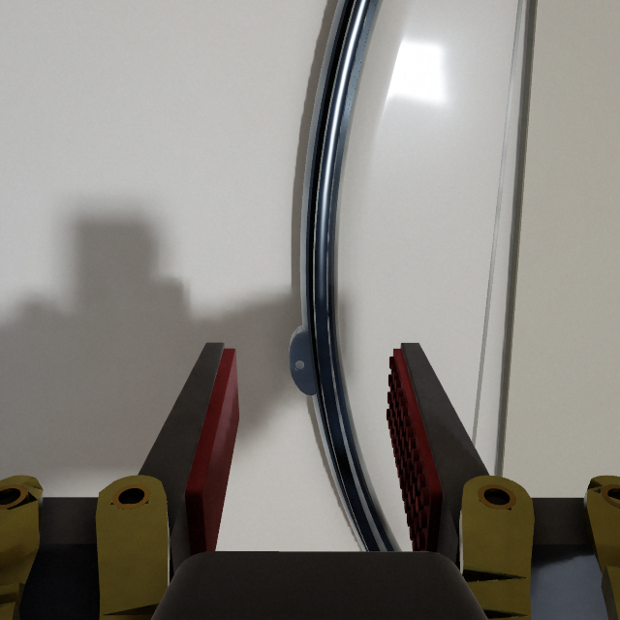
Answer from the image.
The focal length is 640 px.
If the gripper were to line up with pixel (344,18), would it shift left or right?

Right.

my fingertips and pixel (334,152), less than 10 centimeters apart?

Yes.

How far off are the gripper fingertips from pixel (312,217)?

2.9 inches.

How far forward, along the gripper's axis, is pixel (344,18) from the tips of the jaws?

3.0 inches.

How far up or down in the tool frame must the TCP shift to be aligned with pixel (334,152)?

Up: 1.9 inches.

